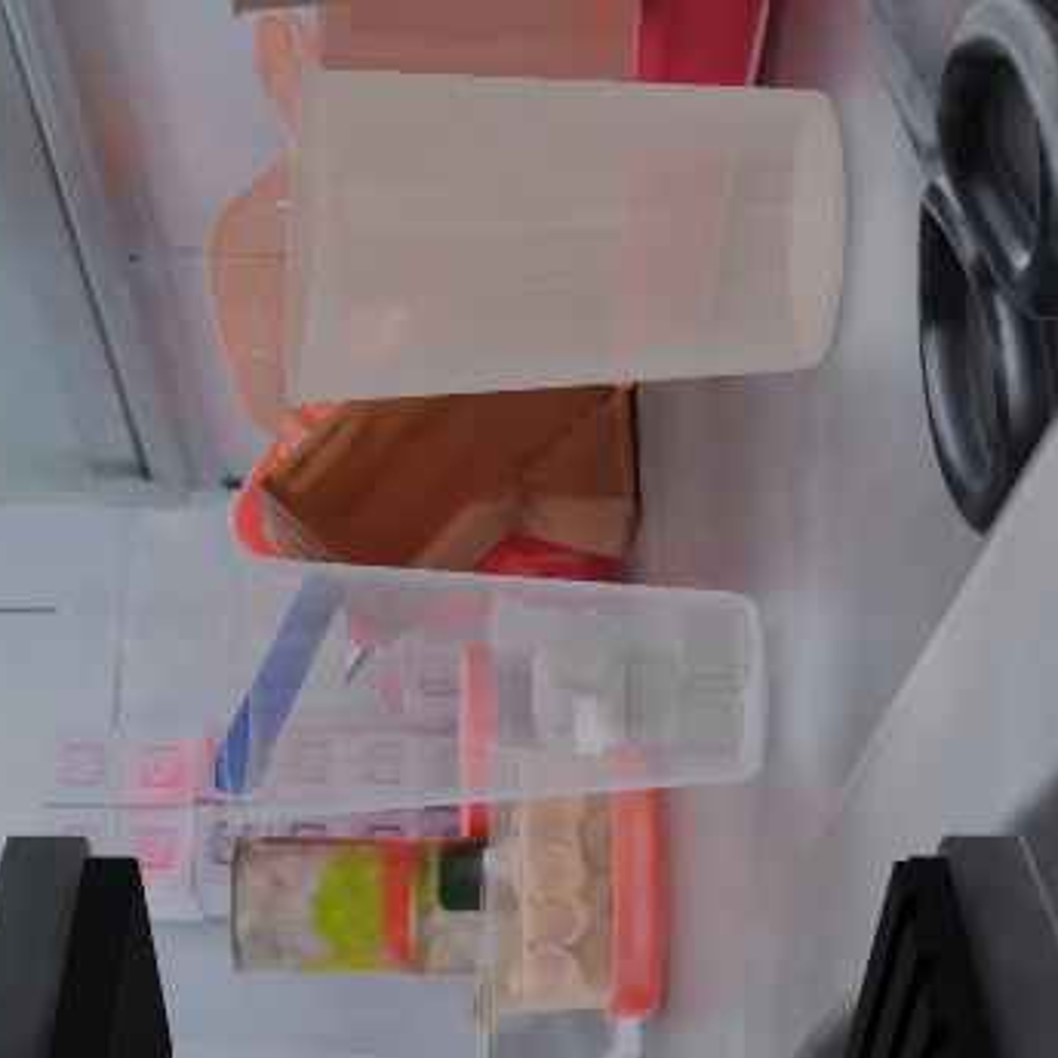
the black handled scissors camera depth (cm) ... 30.0
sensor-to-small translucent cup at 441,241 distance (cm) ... 43.2
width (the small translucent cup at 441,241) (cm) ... 7.3
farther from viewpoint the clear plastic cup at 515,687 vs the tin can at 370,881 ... tin can
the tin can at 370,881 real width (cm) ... 11.1
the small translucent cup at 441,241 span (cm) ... 13.0
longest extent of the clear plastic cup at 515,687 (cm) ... 16.1
